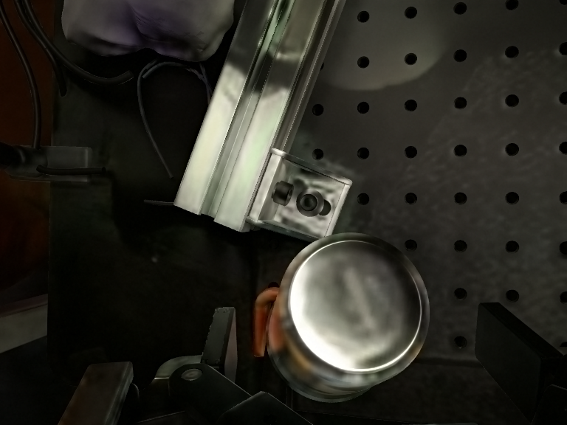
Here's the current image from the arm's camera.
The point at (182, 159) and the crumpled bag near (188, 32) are 8 cm apart.
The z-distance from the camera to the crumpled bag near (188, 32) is 24 cm.
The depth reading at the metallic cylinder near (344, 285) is 15 cm.
